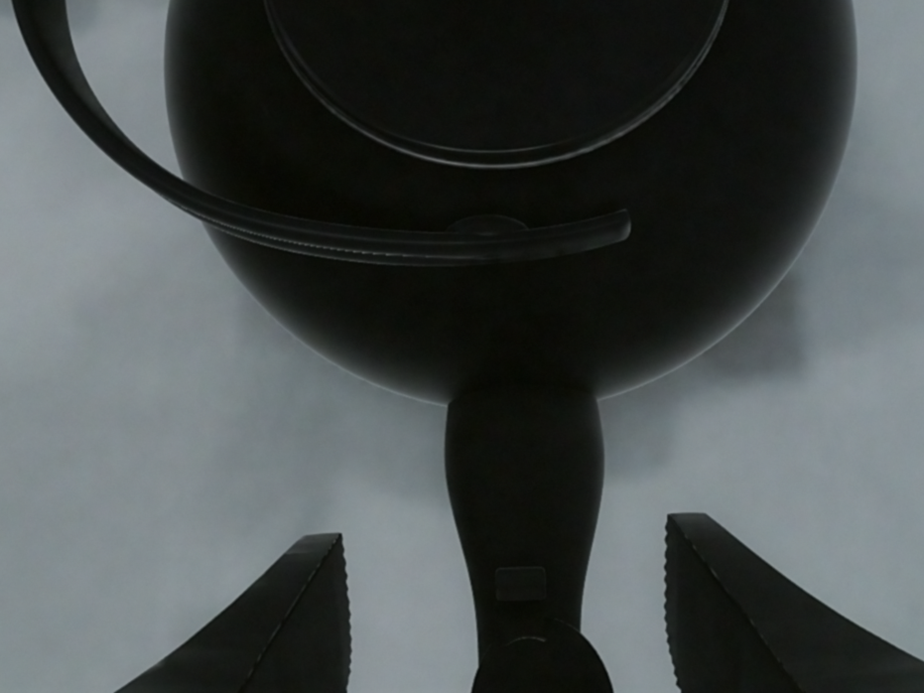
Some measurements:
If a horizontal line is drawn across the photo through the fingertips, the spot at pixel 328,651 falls below it.
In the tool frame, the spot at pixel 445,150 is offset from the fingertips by 0.009 m left, 0.063 m up and 0.009 m forward.
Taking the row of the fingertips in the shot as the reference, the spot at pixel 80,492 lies above it.
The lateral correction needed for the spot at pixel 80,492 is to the left.
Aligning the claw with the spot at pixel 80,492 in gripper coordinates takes 0.102 m left and 0.023 m down.
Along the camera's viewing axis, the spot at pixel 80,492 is 0.192 m out.
